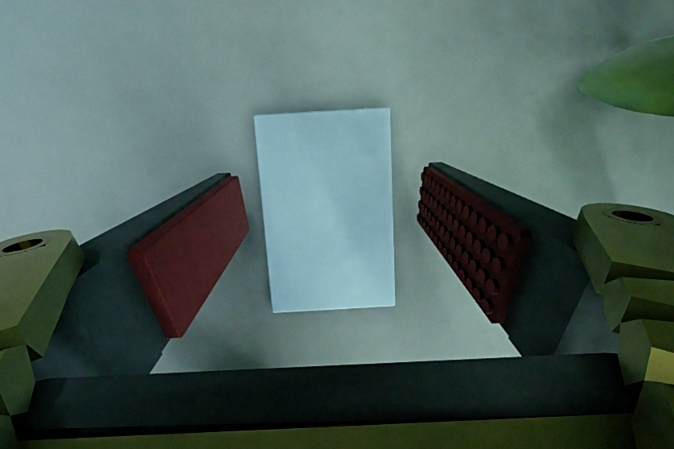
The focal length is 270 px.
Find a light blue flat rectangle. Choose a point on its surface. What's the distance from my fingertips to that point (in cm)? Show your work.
Where the fingertips would meet: pixel (330, 194), depth ≈ 10.5 cm
Light blue flat rectangle: pixel (322, 213), depth ≈ 11.6 cm
Ahead = object depth - fingertip depth = 11.6 - 10.5 = 1.1 cm
Right of the fingertips ≈ -0.4 cm
Down from the fingertips ≈ 0.5 cm
Straight-line distance = √(ahead² + right² + down²) = √(1.1² + (-0.4)² + 0.5²) = 1.3 cm
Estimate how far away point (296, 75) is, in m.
0.112
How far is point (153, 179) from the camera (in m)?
0.117
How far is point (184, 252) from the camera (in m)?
0.060
